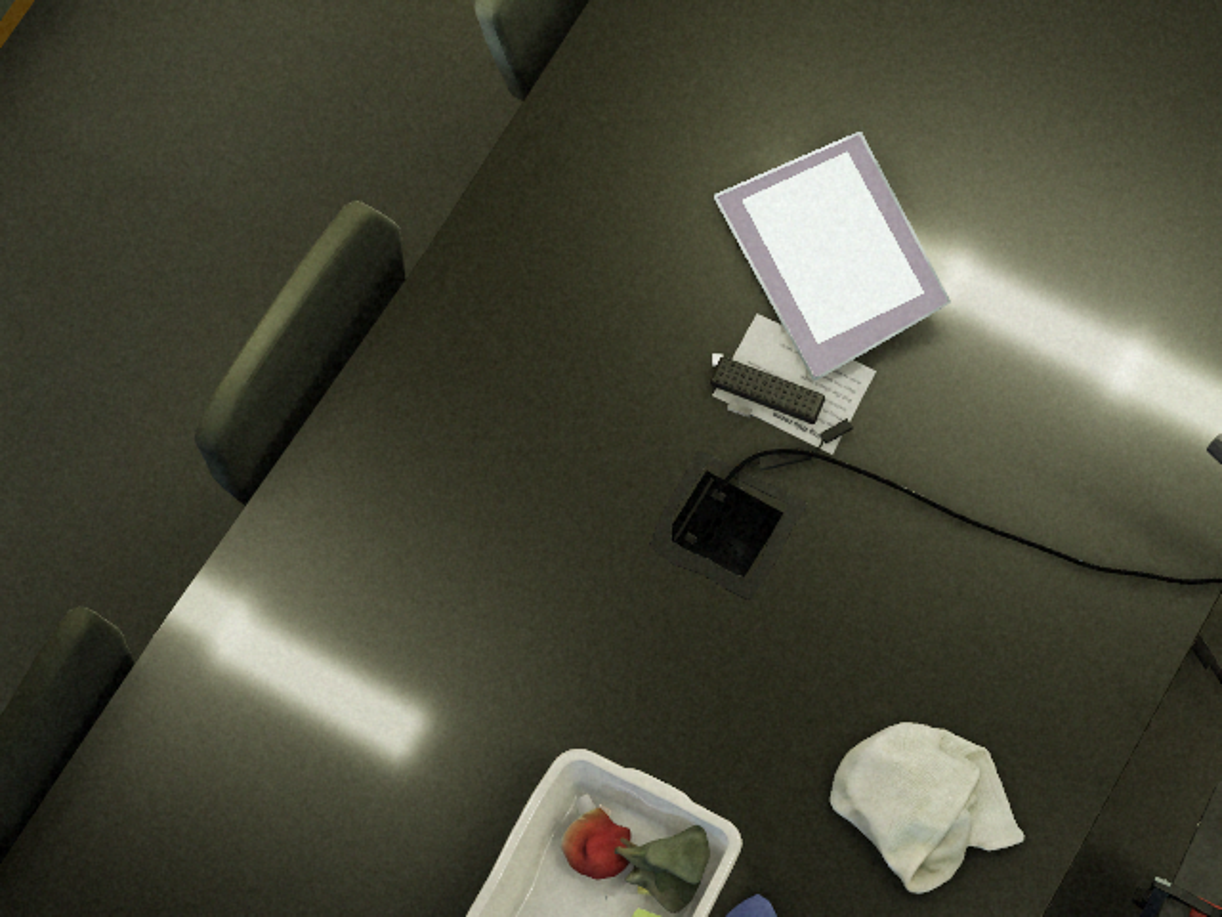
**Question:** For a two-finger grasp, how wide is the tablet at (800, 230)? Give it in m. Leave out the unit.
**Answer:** 0.22

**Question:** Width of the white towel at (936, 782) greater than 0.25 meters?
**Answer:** nope

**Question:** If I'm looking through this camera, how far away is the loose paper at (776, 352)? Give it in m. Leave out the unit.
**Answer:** 3.88

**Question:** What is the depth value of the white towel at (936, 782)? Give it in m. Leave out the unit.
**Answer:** 3.60

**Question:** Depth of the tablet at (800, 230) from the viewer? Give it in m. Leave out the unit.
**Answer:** 3.91

